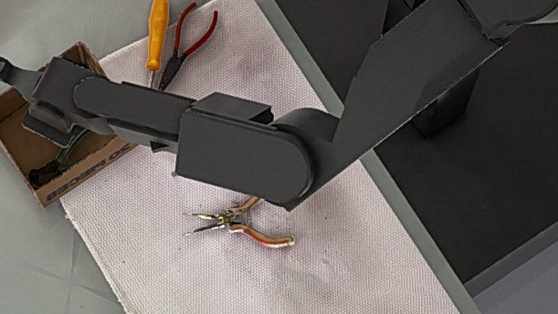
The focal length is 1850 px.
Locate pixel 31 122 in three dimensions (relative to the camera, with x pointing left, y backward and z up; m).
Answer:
(0.312, -2.331, 0.043)

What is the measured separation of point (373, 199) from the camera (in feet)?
7.974

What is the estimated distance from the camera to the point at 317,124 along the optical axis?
2130 mm

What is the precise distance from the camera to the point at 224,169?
83.74 inches

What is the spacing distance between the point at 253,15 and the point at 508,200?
0.670 metres

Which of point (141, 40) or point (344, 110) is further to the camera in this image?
point (141, 40)

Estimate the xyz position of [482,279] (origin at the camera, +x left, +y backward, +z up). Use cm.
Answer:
(-33.3, -301.7, -20.1)

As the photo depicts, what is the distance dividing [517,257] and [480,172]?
0.547 ft

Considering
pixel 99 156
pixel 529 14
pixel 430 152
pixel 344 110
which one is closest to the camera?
pixel 529 14

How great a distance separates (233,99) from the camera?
86.09 inches

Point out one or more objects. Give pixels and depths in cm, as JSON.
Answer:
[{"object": "orange handled screwdriver", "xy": [162, 3], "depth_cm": 248.4}, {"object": "needle-nose pliers", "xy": [261, 239], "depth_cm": 239.5}]

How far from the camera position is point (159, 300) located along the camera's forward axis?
93.71 inches

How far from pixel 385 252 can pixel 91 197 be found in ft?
1.285

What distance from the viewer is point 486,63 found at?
9.991 feet

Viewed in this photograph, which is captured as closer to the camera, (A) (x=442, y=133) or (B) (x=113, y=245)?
(B) (x=113, y=245)

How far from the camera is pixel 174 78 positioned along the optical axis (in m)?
2.476

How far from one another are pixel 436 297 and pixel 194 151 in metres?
0.437

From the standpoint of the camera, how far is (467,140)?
3.003 meters
